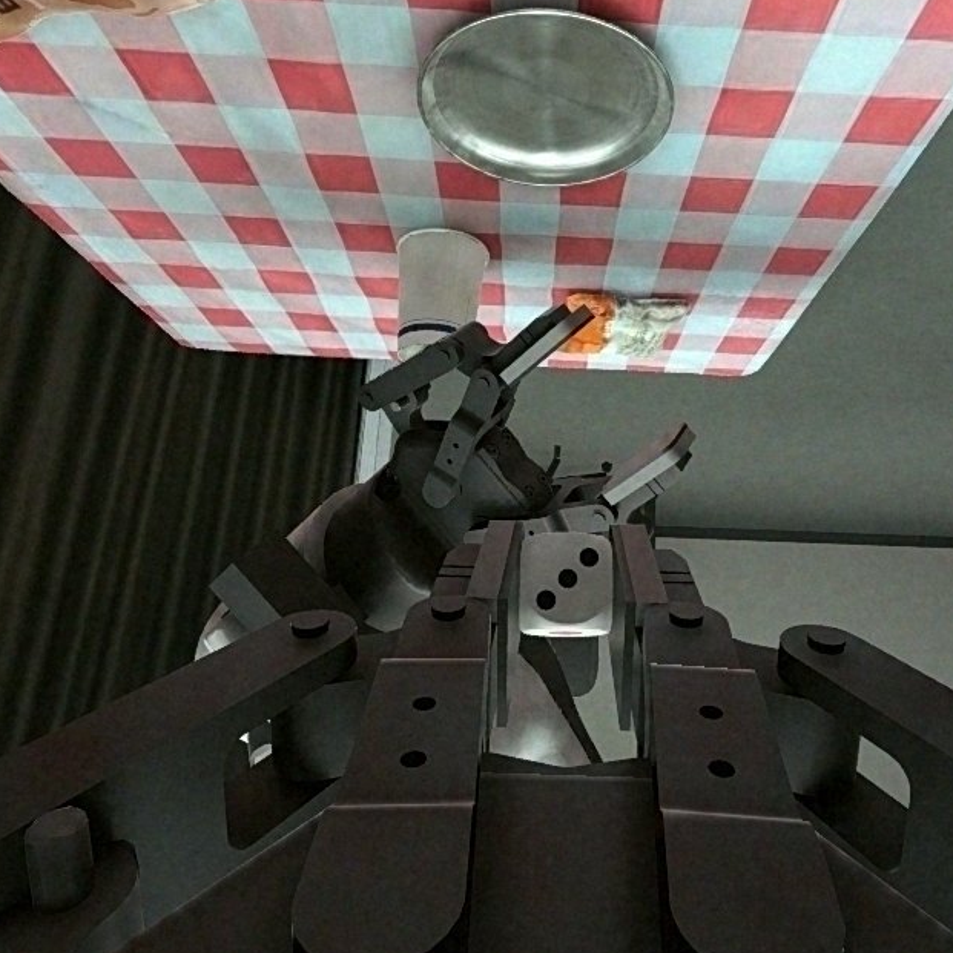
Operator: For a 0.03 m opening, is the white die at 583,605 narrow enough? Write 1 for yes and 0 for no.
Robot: 1
